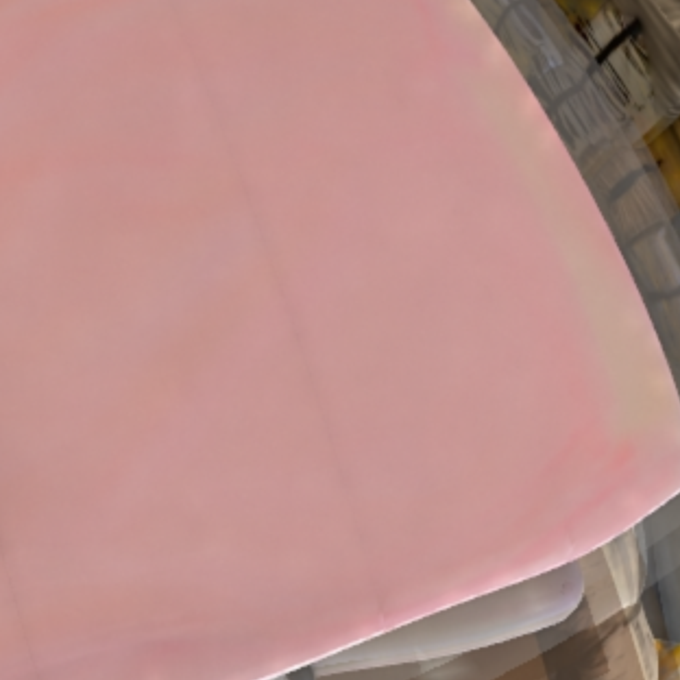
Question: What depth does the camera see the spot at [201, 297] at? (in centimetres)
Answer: From the look of it, the spot at [201, 297] is 14.6 centimetres from the camera.

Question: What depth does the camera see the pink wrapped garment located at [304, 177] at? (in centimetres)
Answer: From the look of it, the pink wrapped garment located at [304, 177] is 16.2 centimetres from the camera.

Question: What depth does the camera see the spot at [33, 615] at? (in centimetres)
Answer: From the look of it, the spot at [33, 615] is 11.6 centimetres from the camera.

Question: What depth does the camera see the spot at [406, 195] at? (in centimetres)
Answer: From the look of it, the spot at [406, 195] is 16.9 centimetres from the camera.

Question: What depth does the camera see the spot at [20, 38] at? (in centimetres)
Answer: From the look of it, the spot at [20, 38] is 15.5 centimetres from the camera.

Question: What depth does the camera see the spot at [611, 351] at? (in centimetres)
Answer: From the look of it, the spot at [611, 351] is 17.5 centimetres from the camera.

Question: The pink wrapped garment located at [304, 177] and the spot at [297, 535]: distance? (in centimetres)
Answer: The spot at [297, 535] lies at a distance from the pink wrapped garment located at [304, 177] of about 9.1 centimetres.

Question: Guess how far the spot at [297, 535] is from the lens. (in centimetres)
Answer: The spot at [297, 535] appears at a camera distance of 13.6 centimetres.

